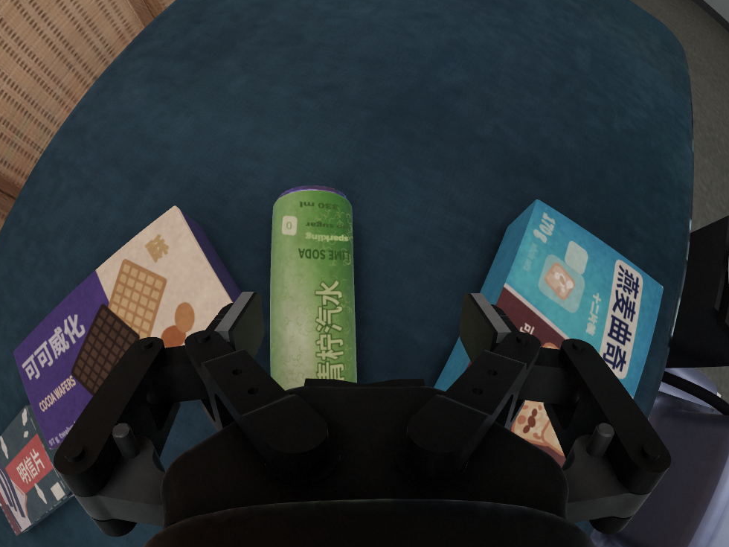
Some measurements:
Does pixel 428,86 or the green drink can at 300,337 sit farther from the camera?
Pixel 428,86
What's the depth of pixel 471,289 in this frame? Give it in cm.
27.1 centimeters
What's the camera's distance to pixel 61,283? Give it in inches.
10.6 inches
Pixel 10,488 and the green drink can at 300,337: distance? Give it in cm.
38.0 centimeters
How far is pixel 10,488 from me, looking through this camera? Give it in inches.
7.8 inches
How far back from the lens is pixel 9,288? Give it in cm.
26.7 centimeters
